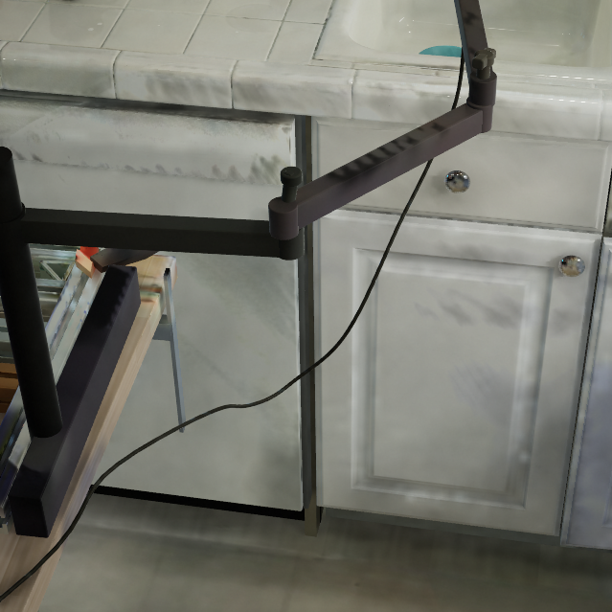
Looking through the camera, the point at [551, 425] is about 2.14 m away.
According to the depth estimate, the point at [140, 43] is 1.91 m from the camera.
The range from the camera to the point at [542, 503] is 2.24 m.
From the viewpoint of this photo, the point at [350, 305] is 2.06 m away.
